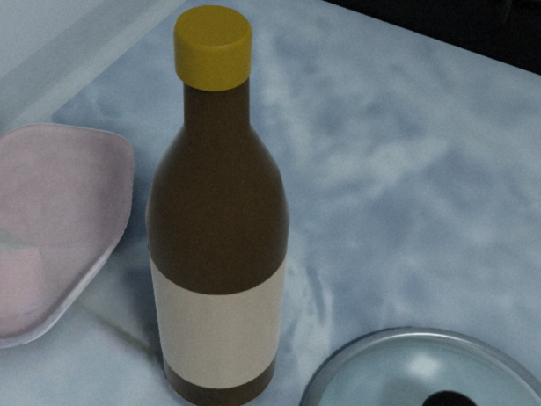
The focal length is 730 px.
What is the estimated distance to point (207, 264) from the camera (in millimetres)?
334

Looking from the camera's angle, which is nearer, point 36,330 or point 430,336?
point 36,330

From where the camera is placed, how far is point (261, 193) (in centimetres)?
32.6

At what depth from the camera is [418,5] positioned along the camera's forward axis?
74.4cm

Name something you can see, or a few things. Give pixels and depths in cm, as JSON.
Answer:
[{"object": "dark sauce bottle", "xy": [235, 252], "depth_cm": 33.2}, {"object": "pink dish", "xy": [25, 266], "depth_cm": 50.2}]

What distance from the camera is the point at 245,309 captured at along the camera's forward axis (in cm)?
36.3

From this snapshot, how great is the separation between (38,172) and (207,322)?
0.833 feet

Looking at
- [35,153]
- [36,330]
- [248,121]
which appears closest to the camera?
[248,121]

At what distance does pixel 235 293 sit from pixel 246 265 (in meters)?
0.020

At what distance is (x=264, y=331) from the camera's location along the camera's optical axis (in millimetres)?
391

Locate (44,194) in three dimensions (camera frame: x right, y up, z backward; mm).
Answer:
(-166, 6, -549)

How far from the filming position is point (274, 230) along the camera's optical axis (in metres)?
0.340

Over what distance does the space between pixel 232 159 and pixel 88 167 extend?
277mm

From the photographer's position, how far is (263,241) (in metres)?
0.337

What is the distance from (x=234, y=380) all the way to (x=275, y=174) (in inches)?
5.42

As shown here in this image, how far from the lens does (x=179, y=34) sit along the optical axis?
0.277 meters

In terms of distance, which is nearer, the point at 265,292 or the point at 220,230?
the point at 220,230

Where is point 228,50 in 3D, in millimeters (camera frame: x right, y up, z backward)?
(-15, 55, -274)
